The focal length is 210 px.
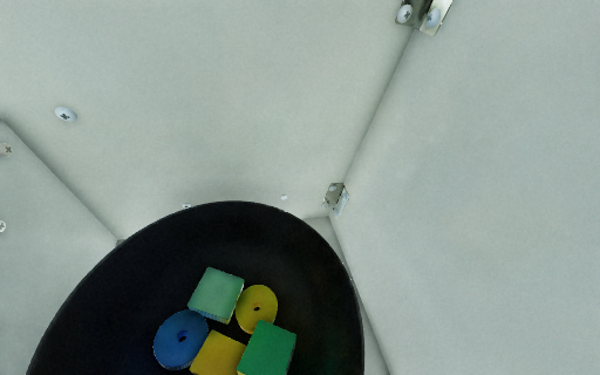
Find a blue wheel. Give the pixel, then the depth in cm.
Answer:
(188, 322), 16.4 cm

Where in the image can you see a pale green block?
[211, 298]

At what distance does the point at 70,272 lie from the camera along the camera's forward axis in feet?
0.522

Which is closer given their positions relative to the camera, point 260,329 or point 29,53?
point 29,53

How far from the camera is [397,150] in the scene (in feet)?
0.515

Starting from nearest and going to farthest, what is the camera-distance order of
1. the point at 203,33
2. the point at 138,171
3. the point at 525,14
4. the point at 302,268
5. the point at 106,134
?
1. the point at 525,14
2. the point at 203,33
3. the point at 106,134
4. the point at 138,171
5. the point at 302,268

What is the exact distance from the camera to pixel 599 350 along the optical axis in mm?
73

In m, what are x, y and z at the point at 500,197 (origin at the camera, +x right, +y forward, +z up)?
(0.092, 0.097, -0.005)

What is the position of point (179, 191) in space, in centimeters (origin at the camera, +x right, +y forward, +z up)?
(-11.0, 19.5, -0.4)

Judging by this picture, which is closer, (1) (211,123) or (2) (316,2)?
(2) (316,2)

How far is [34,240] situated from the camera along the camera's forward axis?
13.3cm

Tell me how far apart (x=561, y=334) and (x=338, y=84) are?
6.52 inches

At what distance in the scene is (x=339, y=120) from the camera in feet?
0.580

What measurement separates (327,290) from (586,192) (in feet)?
0.493

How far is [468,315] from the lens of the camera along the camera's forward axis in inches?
4.55

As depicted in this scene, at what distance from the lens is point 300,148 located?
190 mm

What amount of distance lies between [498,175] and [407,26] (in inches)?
4.17

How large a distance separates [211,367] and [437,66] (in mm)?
238

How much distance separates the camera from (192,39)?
0.115 metres
